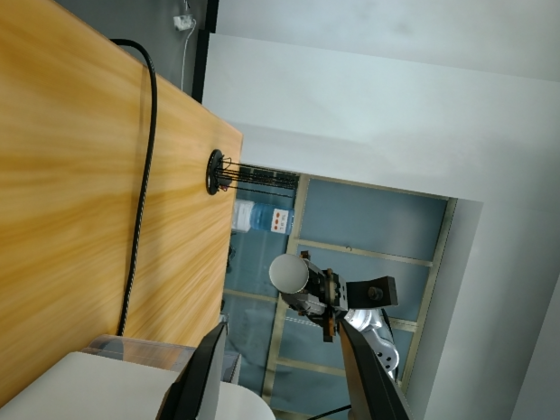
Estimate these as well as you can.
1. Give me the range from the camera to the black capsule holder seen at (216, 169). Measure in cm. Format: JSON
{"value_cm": 64.0}
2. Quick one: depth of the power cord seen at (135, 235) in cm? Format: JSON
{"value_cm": 34.2}
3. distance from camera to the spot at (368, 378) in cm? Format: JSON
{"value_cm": 9.0}
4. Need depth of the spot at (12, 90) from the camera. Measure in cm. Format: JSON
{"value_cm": 18.0}
